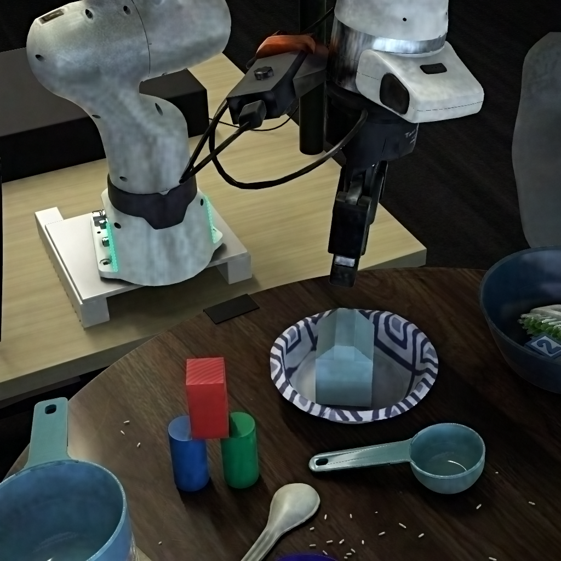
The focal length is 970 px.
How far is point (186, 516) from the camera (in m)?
0.781
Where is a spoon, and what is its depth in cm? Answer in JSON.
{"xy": [296, 503], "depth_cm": 77.3}
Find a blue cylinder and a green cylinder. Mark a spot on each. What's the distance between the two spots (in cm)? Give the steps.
Blue cylinder: pixel (185, 450), depth ≈ 77.0 cm
Green cylinder: pixel (235, 448), depth ≈ 77.3 cm
Offset across the image ≈ 4.0 cm
Depth offset = 77.3 − 77.0 = 0.3 cm
Straight-line distance = √(offset across the image² + depth offset²) = √(4.0² + 0.3²) = 4.0 cm
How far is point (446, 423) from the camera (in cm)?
80.8
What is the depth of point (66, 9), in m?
1.131
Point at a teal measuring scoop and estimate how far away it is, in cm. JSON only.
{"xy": [451, 459], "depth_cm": 81.5}
